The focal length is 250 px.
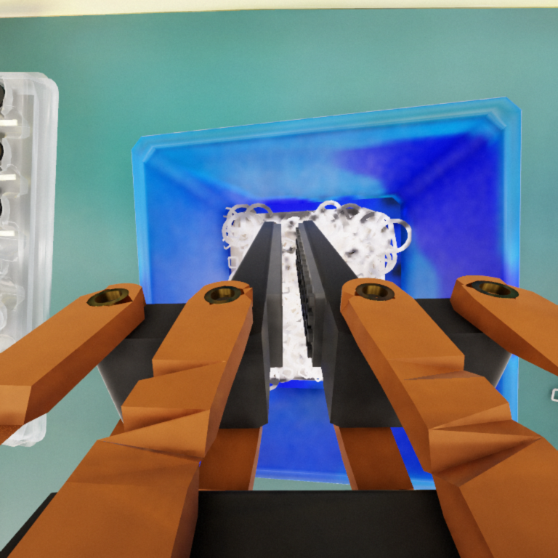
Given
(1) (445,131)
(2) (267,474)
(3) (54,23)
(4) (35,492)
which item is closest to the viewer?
(1) (445,131)

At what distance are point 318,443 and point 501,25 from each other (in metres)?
0.213

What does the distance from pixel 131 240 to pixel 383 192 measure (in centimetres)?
14.3

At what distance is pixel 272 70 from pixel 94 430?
9.40 inches

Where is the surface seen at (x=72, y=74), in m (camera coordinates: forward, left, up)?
(0.150, 0.123, 0.121)

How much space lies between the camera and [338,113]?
0.434 ft

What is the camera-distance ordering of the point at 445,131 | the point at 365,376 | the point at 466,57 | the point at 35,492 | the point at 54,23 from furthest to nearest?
the point at 35,492
the point at 54,23
the point at 466,57
the point at 445,131
the point at 365,376

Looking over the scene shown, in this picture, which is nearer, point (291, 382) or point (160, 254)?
point (160, 254)

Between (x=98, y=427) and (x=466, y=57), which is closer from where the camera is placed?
(x=466, y=57)

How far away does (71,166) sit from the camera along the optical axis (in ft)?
0.503

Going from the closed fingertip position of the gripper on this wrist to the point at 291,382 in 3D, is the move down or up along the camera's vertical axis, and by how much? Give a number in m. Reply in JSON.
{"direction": "down", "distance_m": 0.071}

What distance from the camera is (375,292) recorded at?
1.70 inches

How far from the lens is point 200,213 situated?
0.114m

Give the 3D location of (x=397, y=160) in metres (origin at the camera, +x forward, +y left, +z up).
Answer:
(0.092, -0.043, 0.043)

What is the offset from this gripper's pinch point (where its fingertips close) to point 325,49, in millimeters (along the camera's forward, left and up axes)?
(21, -20, 105)

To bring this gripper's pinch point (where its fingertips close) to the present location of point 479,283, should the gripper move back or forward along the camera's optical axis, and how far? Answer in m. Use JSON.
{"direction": "back", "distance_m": 0.068}

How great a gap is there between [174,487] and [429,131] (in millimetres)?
98

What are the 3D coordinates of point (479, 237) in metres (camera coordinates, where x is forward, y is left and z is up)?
(0.079, -0.062, 0.013)

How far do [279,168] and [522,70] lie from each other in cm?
13.1

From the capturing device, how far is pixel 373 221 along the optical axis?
12.8 centimetres

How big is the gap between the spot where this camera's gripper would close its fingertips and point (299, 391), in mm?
80

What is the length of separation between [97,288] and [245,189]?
0.114m

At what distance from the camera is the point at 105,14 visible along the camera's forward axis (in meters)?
0.145

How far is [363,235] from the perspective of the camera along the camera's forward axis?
126 mm

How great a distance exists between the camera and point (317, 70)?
13.2cm

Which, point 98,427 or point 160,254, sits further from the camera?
point 98,427

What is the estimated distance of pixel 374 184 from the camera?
0.112m
